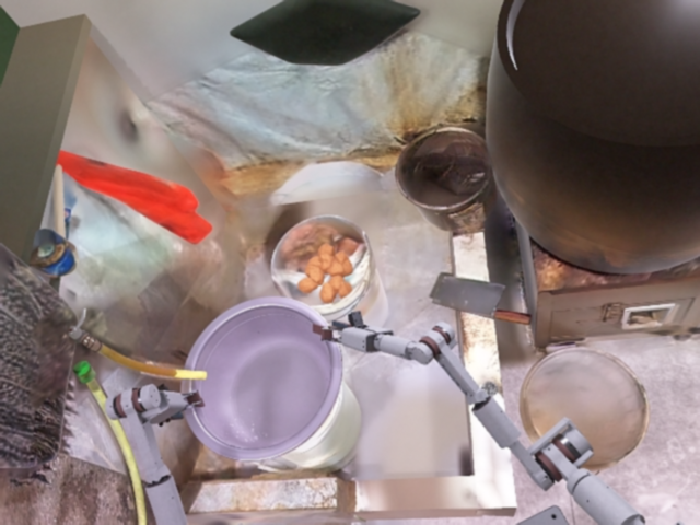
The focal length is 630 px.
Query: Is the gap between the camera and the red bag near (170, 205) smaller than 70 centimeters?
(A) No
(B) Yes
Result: A
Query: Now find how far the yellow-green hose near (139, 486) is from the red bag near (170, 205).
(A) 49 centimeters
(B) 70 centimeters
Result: B
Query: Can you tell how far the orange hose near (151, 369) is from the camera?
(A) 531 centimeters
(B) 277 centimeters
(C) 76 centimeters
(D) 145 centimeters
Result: D
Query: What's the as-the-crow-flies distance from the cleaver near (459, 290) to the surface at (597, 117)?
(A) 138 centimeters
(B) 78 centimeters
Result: B
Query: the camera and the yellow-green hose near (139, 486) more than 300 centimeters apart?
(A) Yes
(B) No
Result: B
